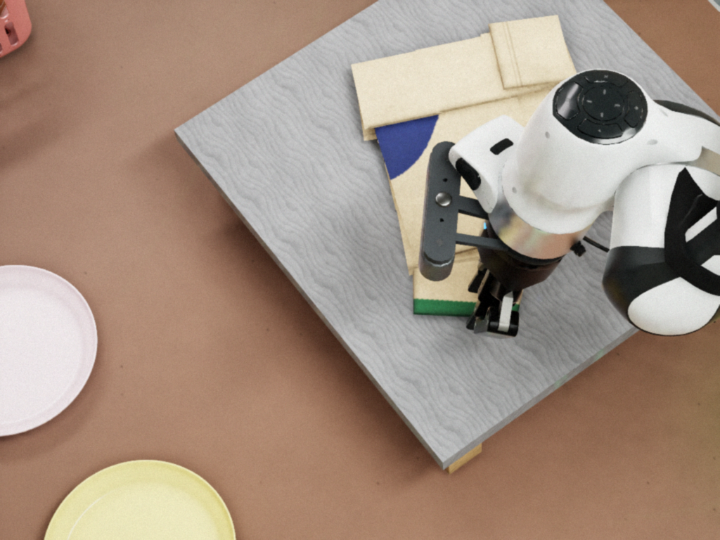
the surface at column 618, row 383 ↔ the surface at column 600, row 506 distance ... 0.13 m
depth at the surface at column 618, row 383 ... 1.72 m
camera depth of the surface at column 535, row 206 ... 1.39 m
sensor-to-surface at column 143, row 339 distance ... 1.78 m
range the surface at column 143, row 339 to the surface at column 535, row 206 ... 0.54 m
the surface at column 140, row 261 distance from the surface at column 418, row 434 ... 0.39 m
